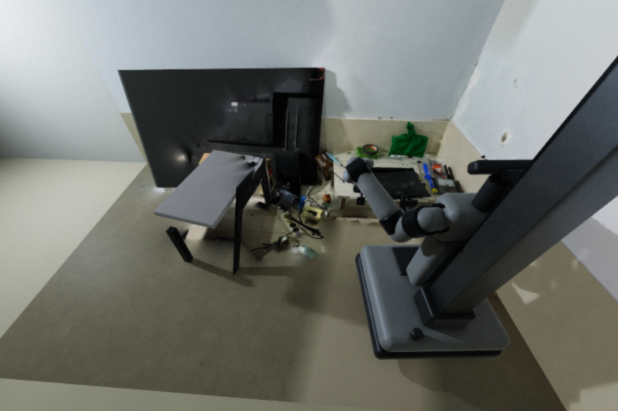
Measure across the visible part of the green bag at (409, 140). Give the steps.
Physical span ≈ 24.0 cm
Edges: (391, 137), (426, 144)
Apparent span = √((426 - 391)² + (144 - 137)²) = 36 px
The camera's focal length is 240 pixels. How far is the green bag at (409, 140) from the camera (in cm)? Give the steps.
Depth = focal length · physical span / apparent span = 240 · 24.0 / 36 = 160.0 cm
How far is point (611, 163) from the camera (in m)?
0.40
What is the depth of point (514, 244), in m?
0.56
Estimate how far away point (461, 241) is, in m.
0.79
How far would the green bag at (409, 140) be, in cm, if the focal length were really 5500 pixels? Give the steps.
Depth = focal length · physical span / apparent span = 5500 · 24.0 / 36 = 3666.7 cm
